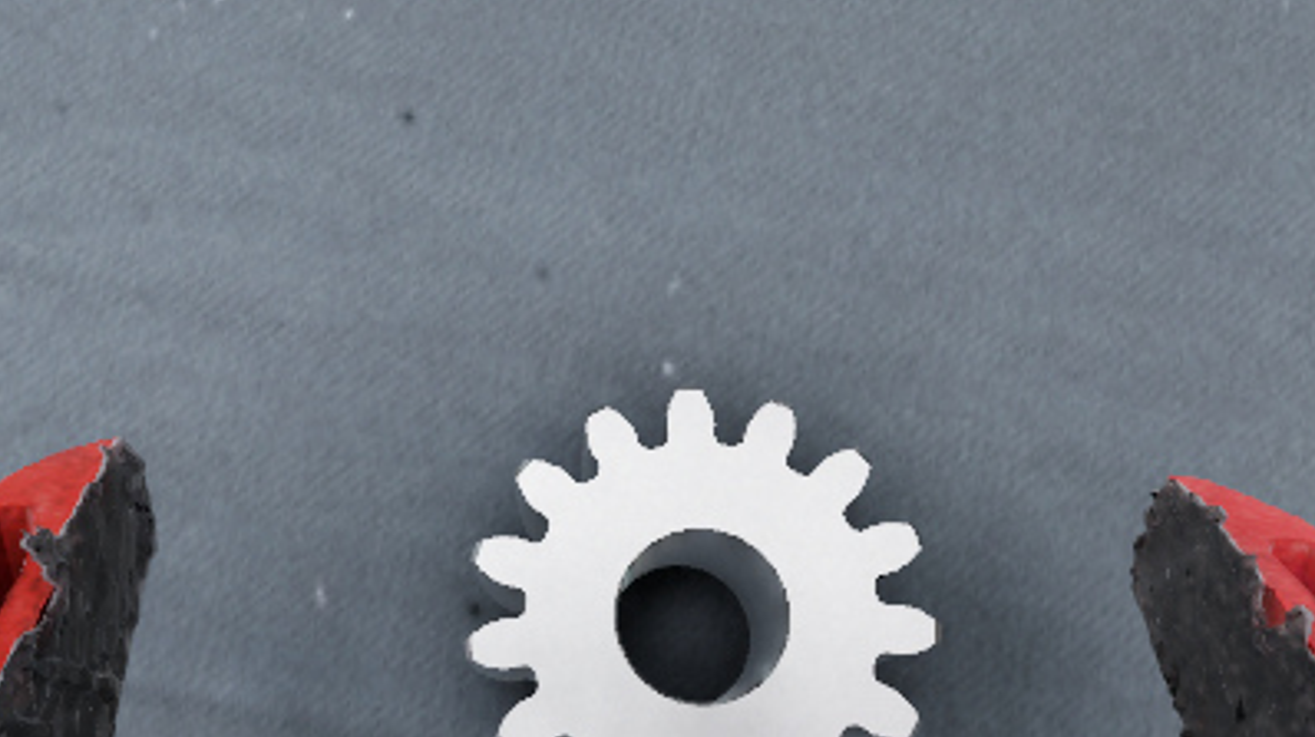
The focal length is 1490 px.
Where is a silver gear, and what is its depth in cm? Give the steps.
Pixel: (784, 566)
Edges: (486, 624), (941, 624)
Span in pixels = 941 − 486 = 455 px
Actual span ≈ 4.0 cm
Depth = focal length × actual span / span in pixels = 1490 × 4.0 / 455 = 13.1 cm
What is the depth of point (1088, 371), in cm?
16.3
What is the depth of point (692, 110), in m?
0.171
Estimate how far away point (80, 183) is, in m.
0.169
